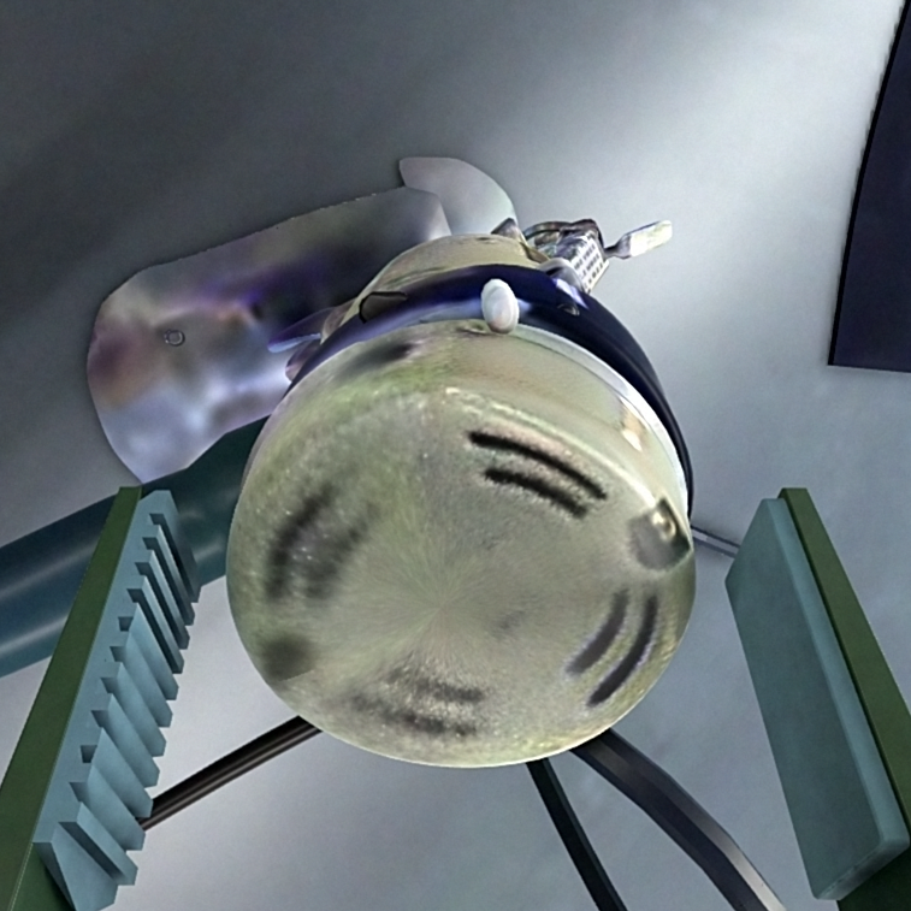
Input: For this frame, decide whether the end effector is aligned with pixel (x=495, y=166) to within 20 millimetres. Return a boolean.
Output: False
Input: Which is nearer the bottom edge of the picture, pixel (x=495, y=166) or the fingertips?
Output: The fingertips
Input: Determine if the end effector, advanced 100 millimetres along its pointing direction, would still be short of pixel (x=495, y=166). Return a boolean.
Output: True
